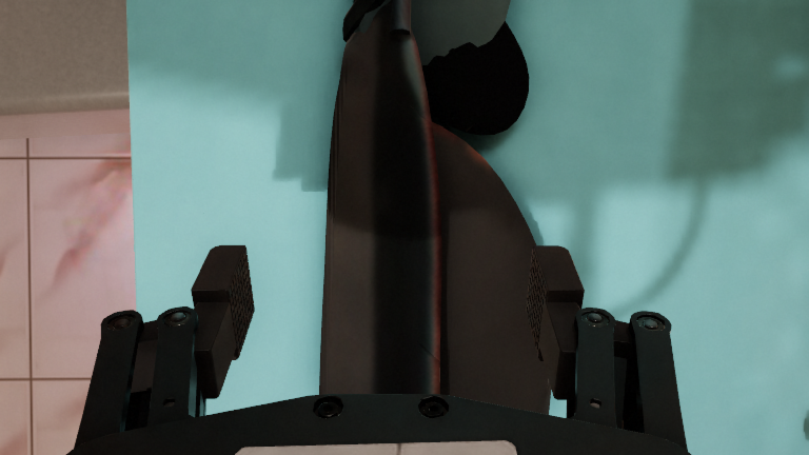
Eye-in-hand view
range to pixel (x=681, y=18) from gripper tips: 12.9 centimeters
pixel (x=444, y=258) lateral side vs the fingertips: right
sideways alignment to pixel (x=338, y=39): left: 1.7 centimeters
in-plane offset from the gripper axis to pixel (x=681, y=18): right: 8.8 centimeters and up: 4.2 centimeters
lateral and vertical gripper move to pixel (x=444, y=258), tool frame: right: 1.5 centimeters and down: 1.5 centimeters
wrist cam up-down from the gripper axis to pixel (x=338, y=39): up: 3.6 centimeters
